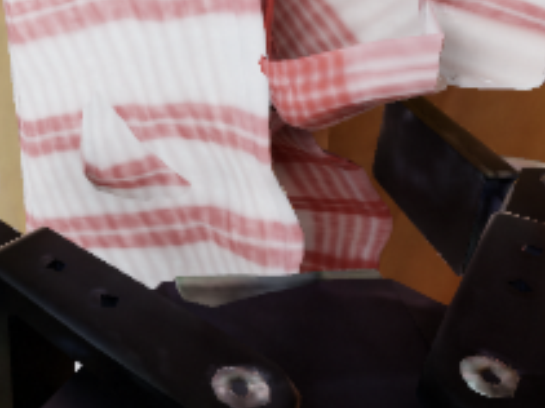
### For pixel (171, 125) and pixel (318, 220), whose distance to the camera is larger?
pixel (318, 220)

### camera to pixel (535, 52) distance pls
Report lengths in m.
approximately 0.132 m

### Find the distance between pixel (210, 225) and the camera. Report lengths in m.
approximately 0.170 m

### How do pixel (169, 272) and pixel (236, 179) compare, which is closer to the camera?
pixel (236, 179)

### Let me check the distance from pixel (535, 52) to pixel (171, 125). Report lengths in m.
approximately 0.068 m

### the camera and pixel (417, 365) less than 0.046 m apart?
nope

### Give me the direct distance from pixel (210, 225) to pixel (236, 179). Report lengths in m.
approximately 0.016 m

